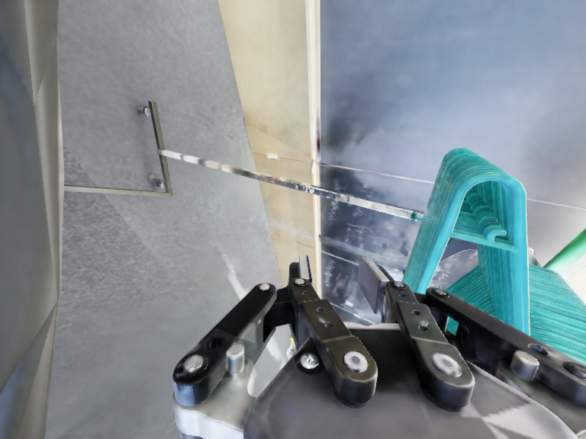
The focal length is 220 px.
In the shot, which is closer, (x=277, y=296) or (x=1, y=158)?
(x=1, y=158)

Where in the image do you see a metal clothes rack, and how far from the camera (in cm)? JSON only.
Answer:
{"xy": [390, 207], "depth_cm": 64.3}

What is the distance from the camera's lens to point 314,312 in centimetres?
8.4

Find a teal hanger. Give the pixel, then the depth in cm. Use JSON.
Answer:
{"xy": [520, 298], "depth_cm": 20.0}

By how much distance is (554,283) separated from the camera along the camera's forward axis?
1.107 feet

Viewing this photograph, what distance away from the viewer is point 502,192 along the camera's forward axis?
20.2 cm

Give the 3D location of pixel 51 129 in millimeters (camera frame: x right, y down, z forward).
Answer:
(-25, -9, 22)

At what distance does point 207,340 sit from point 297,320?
38 millimetres

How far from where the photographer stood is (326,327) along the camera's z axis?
0.251 feet

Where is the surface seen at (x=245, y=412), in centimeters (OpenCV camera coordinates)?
(-1.3, 5.5, 6.1)

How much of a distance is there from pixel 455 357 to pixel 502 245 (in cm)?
19.2

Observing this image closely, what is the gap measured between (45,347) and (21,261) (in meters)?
0.011

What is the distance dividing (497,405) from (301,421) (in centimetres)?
5.4

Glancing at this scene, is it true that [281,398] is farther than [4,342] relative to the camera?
Yes

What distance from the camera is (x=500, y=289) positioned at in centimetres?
26.8

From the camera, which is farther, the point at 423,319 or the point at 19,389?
the point at 423,319

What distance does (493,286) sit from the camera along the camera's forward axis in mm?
311

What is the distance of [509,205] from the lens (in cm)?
18.6

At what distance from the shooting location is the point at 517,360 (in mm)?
73
